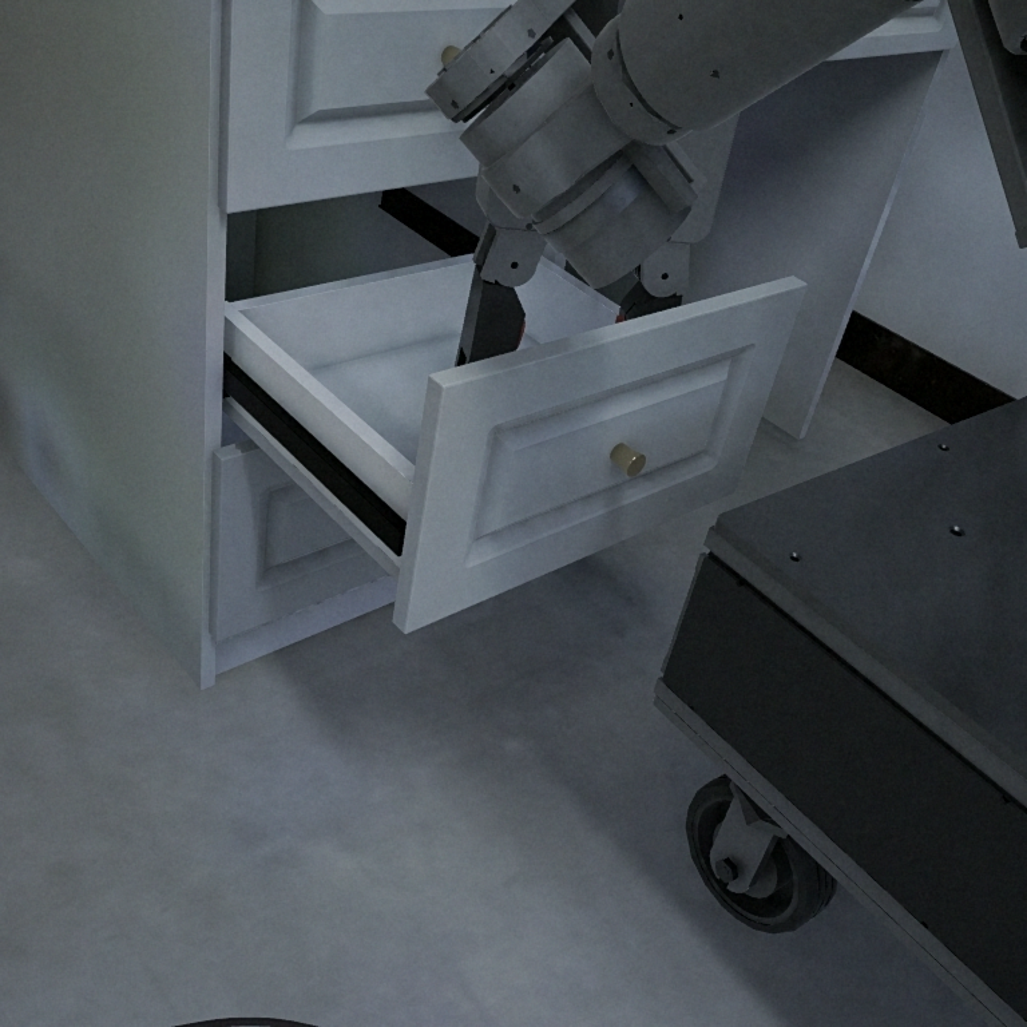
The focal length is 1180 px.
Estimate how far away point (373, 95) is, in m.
0.905
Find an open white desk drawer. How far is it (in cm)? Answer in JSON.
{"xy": [633, 458], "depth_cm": 90.0}
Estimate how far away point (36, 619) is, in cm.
122.1
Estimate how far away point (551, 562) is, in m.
0.948
